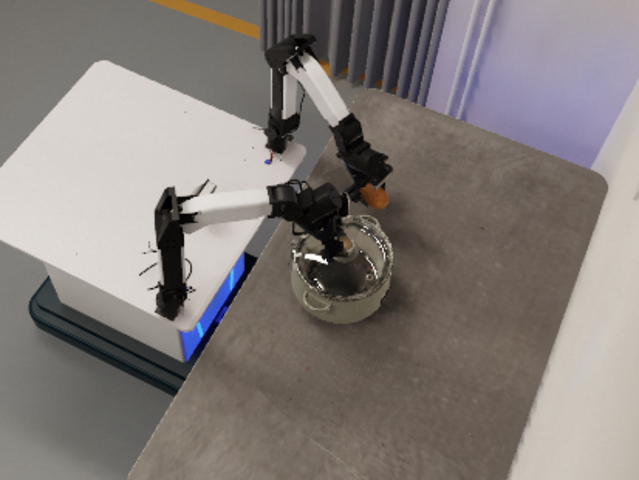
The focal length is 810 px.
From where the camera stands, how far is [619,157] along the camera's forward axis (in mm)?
2403

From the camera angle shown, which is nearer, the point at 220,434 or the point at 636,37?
the point at 220,434

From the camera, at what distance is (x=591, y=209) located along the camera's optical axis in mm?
2262

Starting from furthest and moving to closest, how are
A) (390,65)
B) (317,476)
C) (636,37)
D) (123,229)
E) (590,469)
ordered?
(390,65)
(636,37)
(123,229)
(317,476)
(590,469)

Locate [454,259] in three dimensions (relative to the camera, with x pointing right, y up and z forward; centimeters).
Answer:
(35.6, -5.1, 215.3)

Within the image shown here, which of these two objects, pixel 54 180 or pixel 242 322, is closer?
pixel 242 322

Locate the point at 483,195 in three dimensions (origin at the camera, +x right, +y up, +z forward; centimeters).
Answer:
(45.6, 12.3, 227.2)

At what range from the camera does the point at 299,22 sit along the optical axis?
335.3 centimetres

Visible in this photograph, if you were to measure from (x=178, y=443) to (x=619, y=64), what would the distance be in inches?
78.95

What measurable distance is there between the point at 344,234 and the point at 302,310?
0.27 m

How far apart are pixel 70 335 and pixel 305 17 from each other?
157.4 centimetres

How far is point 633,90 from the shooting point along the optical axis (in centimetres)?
285.6

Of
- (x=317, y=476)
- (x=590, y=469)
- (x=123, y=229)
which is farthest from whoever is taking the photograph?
(x=123, y=229)

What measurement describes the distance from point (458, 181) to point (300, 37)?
639 millimetres

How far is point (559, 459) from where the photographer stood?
1367 mm

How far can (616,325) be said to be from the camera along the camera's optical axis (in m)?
1.37

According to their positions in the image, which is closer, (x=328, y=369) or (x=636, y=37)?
(x=328, y=369)

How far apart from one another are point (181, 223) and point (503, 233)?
95.0 cm

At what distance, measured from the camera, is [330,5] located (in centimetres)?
331.2

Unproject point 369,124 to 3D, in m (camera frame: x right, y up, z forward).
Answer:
(0.145, 0.340, 2.396)

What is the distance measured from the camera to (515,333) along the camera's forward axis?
204.2cm

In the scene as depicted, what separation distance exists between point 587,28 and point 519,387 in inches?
56.03

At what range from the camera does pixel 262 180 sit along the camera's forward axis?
2.26 metres
